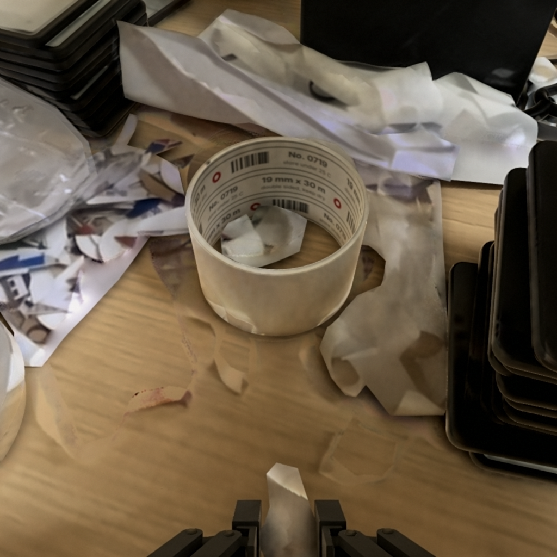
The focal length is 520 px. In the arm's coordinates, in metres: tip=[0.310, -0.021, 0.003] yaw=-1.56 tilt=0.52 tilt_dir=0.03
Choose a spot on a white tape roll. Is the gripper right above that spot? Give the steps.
White tape roll: pixel (229, 176)
Going straight down, the gripper lands at: (286, 551)
Error right in the image: about -0.028 m
Error up in the image: about 0.173 m
Image right, in the arm's axes = (cos(yaw), sin(yaw)) = (cos(-1.56), sin(-1.56)) = (0.011, -1.000)
Image up, in the arm's axes = (-sin(yaw), cos(yaw)) = (1.000, 0.011)
Move = error right * image right + error up * image up = -0.028 * (0.011, -1.000) + 0.173 * (1.000, 0.011) = (0.173, 0.030) m
New position = tip + move = (0.310, -0.021) + (0.173, 0.030) = (0.483, 0.009) m
Distance to move = sqrt(0.173^2 + 0.030^2) = 0.176 m
Lined up (within 0.02 m)? 0.176 >= 0.02, so no
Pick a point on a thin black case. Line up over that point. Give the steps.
Thin black case: pixel (105, 111)
Going straight down, the gripper lands at: (286, 551)
Error right in the image: about -0.120 m
Error up in the image: about 0.263 m
Image right, in the arm's axes = (cos(yaw), sin(yaw)) = (cos(-1.56), sin(-1.56)) = (0.011, -1.000)
Image up, in the arm's axes = (-sin(yaw), cos(yaw)) = (1.000, 0.011)
Move = error right * image right + error up * image up = -0.120 * (0.011, -1.000) + 0.263 * (1.000, 0.011) = (0.262, 0.123) m
New position = tip + move = (0.310, -0.021) + (0.262, 0.123) = (0.572, 0.102) m
Distance to move = sqrt(0.262^2 + 0.123^2) = 0.289 m
Lined up to begin with (within 0.02 m)? 0.289 >= 0.02, so no
